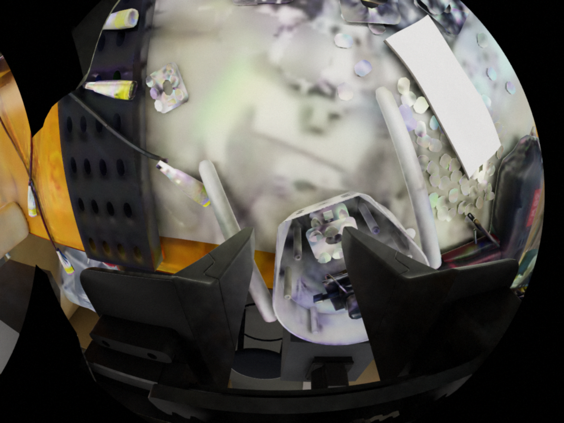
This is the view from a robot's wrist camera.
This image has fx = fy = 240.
Input: In this image, how far are the gripper's fingertips from the white rectangular strip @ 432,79?
A. 21.9cm
B. 11.0cm
C. 15.5cm
Output: C
Input: If the gripper were to line up with point 325,85, would it shift left or right?
A. left
B. right
Output: B
Input: Should the TCP slide left or right to align with point 308,179?
A. right
B. left
Output: A
Input: Where do I need to move, side to side and up and down, to be pointing at the square plate @ 348,6?
A. left: 3.8cm / up: 14.0cm
B. right: 3.8cm / down: 14.0cm
C. left: 3.8cm / down: 14.0cm
D. right: 3.8cm / up: 14.0cm
Output: D
Input: Is point 535,191 leftward or rightward of the gripper?
A. right
B. left
Output: A
Input: How far must the end effector move forward until its tips are level with the square plate @ 348,6?
A. 6.6cm
B. 13.9cm
Output: A
Input: what depth is point 308,179 at
A. 9.9cm
B. 18.7cm
C. 35.4cm
Output: B
